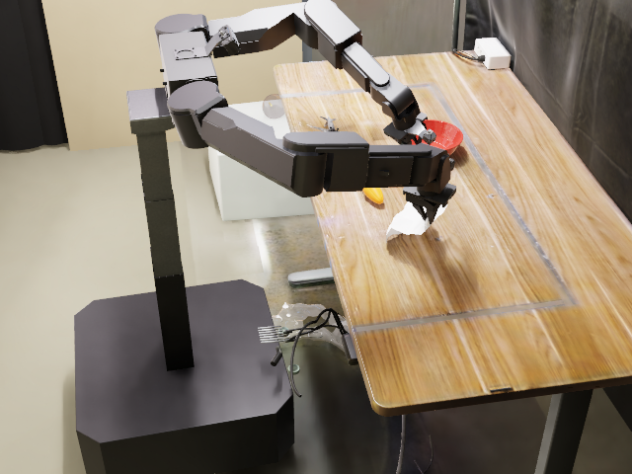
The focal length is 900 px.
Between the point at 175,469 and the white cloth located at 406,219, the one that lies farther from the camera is the point at 175,469.
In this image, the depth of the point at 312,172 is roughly 1.7m.
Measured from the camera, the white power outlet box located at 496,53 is 2.8m away.
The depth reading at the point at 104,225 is 3.6m.
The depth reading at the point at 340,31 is 2.3m.
